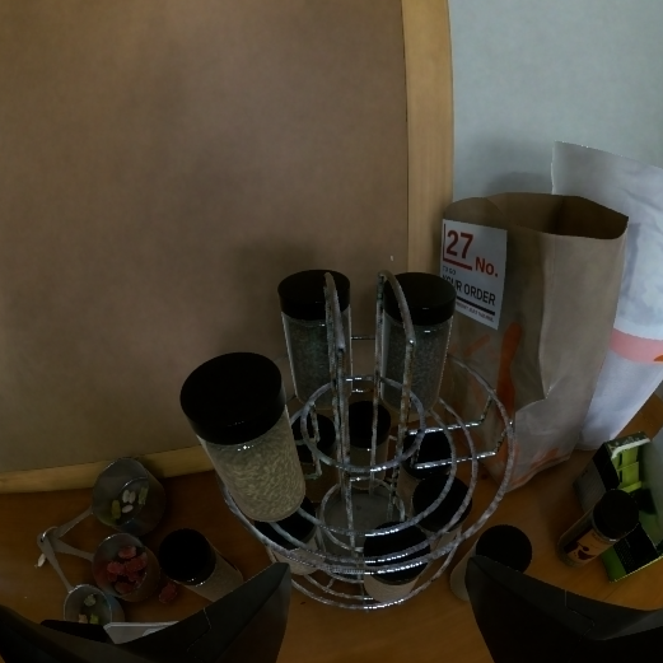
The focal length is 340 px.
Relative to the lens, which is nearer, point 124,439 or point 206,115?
point 206,115

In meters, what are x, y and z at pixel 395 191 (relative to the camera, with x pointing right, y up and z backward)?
(0.050, 0.114, -0.255)

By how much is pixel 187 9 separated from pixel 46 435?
422mm

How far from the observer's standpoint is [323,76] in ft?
0.65

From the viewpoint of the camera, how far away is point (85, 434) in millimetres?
287

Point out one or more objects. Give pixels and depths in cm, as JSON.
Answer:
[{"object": "wire spice rack", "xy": [359, 512], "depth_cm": 29.8}]

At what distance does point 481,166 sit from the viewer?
39.2 cm

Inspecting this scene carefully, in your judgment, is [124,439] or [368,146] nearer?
[368,146]

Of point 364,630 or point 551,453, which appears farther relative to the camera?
point 551,453

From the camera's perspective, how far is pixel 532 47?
0.972 feet

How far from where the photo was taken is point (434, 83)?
212 mm

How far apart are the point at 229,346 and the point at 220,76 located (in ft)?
0.71

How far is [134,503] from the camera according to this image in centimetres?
30.7

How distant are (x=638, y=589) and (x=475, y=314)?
0.35 m

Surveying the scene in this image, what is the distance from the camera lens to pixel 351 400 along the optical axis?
354 mm

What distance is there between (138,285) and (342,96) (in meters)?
0.21

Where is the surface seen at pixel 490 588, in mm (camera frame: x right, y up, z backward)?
(38, -63, -60)

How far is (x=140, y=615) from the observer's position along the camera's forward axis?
0.675 feet
